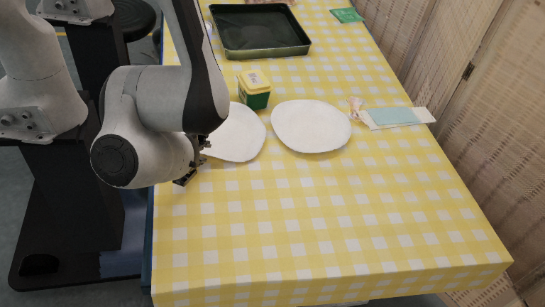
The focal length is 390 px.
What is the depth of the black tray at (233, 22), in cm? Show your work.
Actual size ≈ 28.3 cm
Edges: (216, 32), (303, 30)
Size in the image = √((303 − 216)² + (32 − 30)²) = 87 px
Depth = focal length × actual size / size in the image = 390 × 28.3 / 87 = 126.9 cm
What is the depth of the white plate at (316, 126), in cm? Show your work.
Actual size ≈ 20.0 cm
Edges: (272, 126), (351, 126)
Size in the image = 351 − 272 = 79 px
Depth = focal length × actual size / size in the image = 390 × 20.0 / 79 = 98.7 cm
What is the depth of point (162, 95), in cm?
52.5
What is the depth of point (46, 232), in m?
1.435
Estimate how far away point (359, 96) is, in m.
1.110
